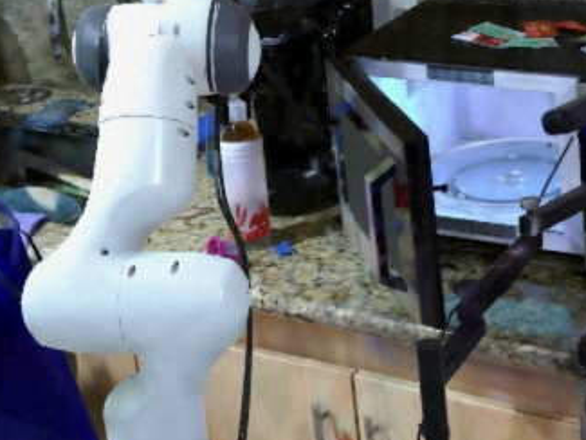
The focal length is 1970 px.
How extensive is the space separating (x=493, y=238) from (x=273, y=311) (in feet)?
1.06

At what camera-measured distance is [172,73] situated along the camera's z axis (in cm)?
215.5

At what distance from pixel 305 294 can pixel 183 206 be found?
0.60 metres

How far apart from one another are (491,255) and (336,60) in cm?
35.3

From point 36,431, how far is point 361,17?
789 millimetres

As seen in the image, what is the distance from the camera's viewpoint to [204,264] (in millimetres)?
2089

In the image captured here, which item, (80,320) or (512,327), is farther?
(512,327)

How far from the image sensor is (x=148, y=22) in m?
2.25

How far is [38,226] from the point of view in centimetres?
307.8

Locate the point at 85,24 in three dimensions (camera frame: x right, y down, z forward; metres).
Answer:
(-0.238, -0.225, 2.259)

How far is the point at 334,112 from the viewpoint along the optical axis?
276.7cm

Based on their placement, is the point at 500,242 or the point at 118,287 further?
the point at 500,242

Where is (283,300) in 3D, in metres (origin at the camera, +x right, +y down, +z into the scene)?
(-0.012, 0.111, 2.732)

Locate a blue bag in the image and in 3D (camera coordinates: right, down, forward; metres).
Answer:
(27, 413), at (-0.370, 0.271, 2.756)

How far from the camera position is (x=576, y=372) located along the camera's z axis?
2.47 m

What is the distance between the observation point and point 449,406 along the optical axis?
2.65 metres

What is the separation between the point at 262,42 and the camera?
288.0 centimetres

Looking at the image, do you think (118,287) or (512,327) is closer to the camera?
(118,287)
